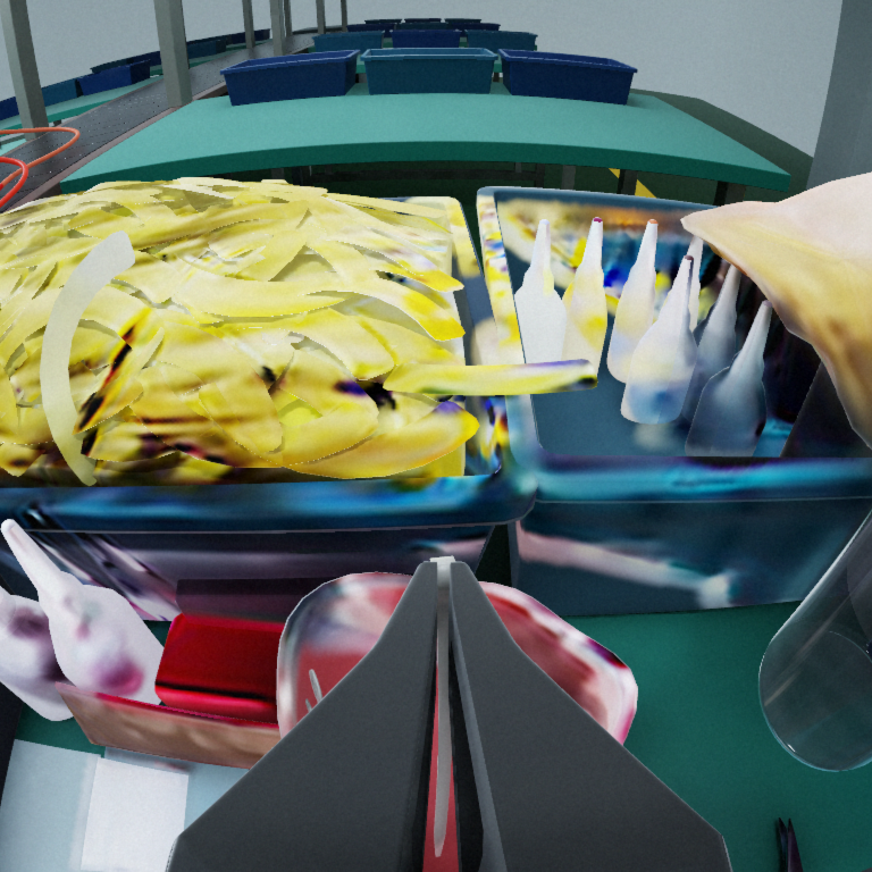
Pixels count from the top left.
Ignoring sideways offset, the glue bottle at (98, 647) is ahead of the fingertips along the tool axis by 1.8 cm.
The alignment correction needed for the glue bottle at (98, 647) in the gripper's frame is 10.7 cm to the left and 5.5 cm down.
